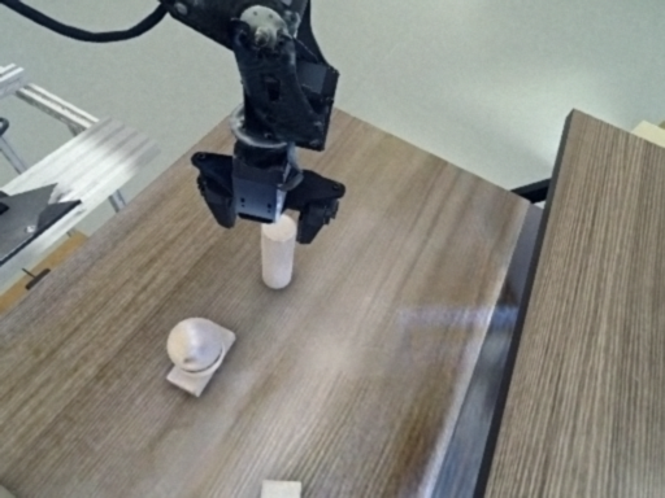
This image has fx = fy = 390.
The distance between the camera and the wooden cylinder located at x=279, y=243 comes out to 32.5 centimeters.
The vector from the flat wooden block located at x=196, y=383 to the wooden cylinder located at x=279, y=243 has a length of 13.8 centimeters.
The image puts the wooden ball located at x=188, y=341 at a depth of 29.7 centimeters.
